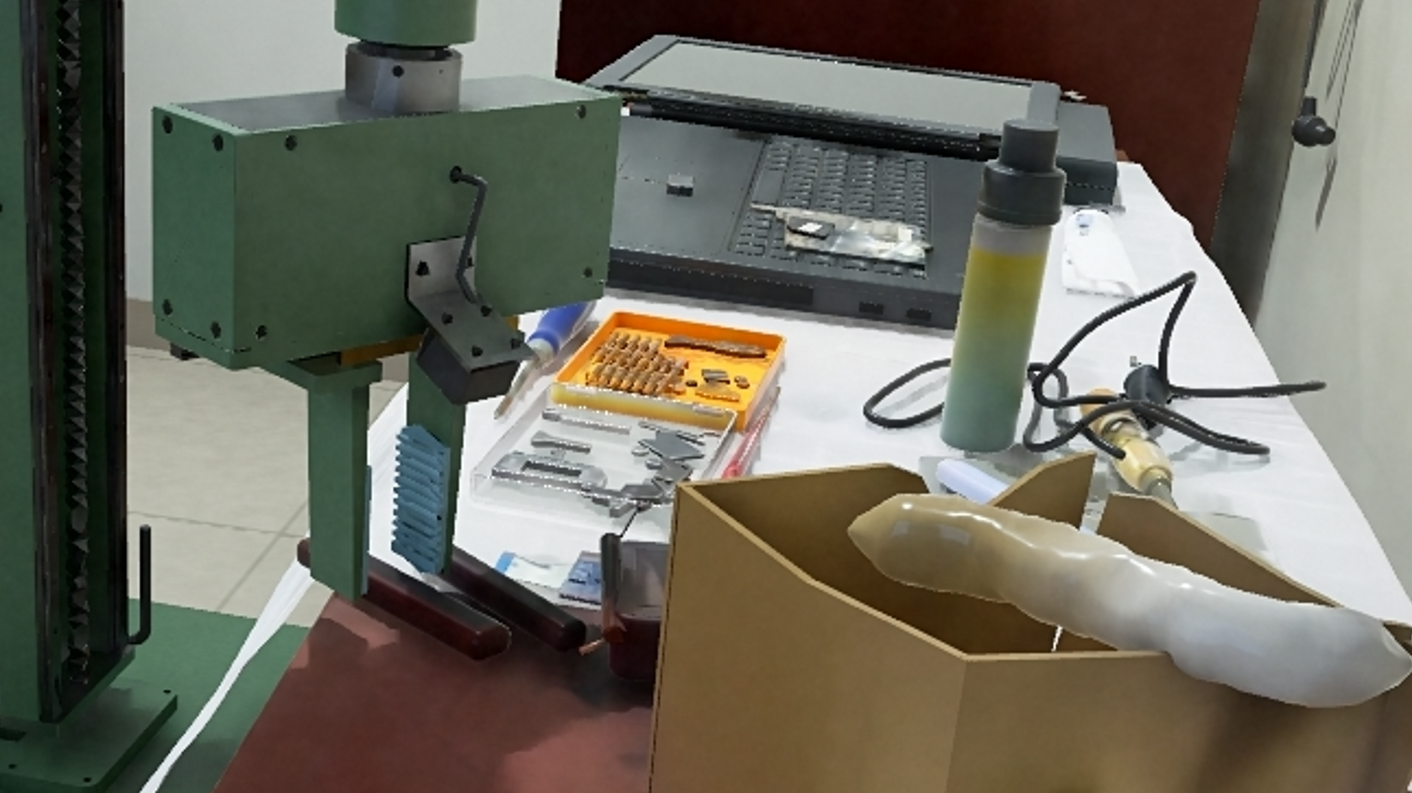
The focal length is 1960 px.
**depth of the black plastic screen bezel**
1539 millimetres

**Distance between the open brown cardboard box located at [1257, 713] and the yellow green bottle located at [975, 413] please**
388 millimetres

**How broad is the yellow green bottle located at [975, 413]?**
33 millimetres

